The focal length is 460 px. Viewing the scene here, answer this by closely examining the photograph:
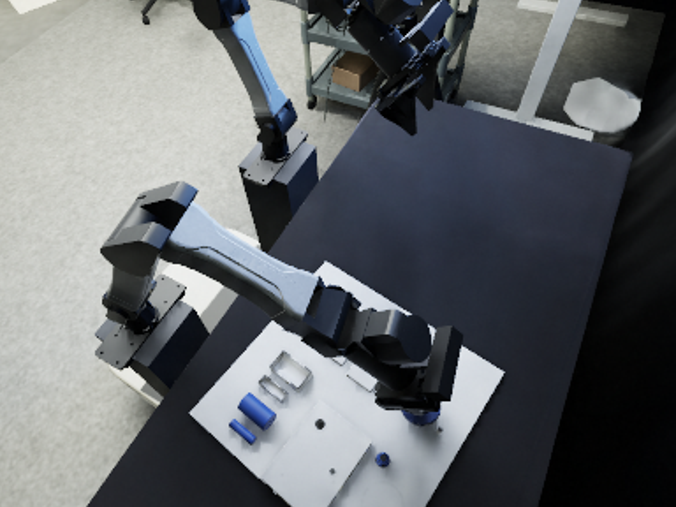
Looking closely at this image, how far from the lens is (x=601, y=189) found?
1.043 meters

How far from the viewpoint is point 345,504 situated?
69.9 cm

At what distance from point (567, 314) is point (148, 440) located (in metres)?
0.772

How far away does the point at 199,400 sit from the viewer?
31.26 inches

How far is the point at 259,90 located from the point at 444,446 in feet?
2.444

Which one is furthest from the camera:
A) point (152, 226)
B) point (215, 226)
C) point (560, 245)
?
point (560, 245)

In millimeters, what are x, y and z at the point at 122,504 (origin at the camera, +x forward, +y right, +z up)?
(704, -339, -393)

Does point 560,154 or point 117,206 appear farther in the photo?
point 117,206

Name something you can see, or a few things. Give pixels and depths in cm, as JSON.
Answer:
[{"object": "large blue cylinder", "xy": [266, 419], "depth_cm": 73.6}]

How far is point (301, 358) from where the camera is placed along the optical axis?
828 mm

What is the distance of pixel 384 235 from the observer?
3.233 ft

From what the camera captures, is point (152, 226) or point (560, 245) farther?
point (560, 245)

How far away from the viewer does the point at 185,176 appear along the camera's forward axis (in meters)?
2.273

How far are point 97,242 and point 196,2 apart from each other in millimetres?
1558

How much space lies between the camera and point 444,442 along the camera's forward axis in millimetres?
748

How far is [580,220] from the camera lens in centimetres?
99.6

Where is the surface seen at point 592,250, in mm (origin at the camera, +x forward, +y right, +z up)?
(953, 499, 5)

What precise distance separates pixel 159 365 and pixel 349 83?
189.2 centimetres
